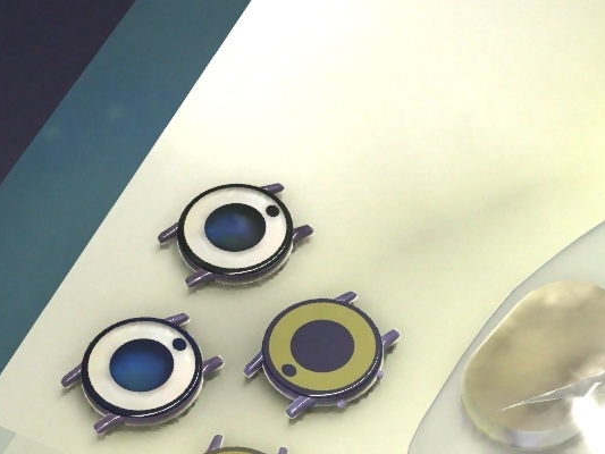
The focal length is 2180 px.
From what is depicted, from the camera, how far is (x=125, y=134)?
0.95 m

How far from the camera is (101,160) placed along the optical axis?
93.8cm

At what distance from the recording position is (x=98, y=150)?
942 mm

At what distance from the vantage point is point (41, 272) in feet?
2.96

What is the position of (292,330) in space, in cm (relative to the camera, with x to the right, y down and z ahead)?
(-0.4, 4.1, 86.5)

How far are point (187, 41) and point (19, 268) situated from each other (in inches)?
5.61

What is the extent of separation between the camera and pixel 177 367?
855 millimetres

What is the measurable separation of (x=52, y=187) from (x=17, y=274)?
0.05 meters

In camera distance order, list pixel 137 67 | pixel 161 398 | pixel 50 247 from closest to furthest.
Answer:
pixel 161 398, pixel 50 247, pixel 137 67

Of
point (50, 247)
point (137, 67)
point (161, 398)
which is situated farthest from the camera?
point (137, 67)

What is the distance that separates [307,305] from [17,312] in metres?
0.12

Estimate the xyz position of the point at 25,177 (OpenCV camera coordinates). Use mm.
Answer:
(-119, -21, 933)

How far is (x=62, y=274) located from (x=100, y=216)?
33 mm

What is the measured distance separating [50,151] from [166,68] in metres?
0.07

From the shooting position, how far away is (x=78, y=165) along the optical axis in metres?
0.94

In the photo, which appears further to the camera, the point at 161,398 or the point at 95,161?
the point at 95,161

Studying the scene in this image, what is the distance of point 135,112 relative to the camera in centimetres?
95.4

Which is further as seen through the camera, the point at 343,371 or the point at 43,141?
the point at 43,141

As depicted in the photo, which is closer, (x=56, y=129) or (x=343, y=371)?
(x=343, y=371)

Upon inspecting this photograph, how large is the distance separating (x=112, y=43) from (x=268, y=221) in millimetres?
134

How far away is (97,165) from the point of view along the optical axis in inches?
36.87

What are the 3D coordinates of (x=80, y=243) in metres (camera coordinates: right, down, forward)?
(-0.093, 0.007, 0.911)

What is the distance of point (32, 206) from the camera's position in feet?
3.03
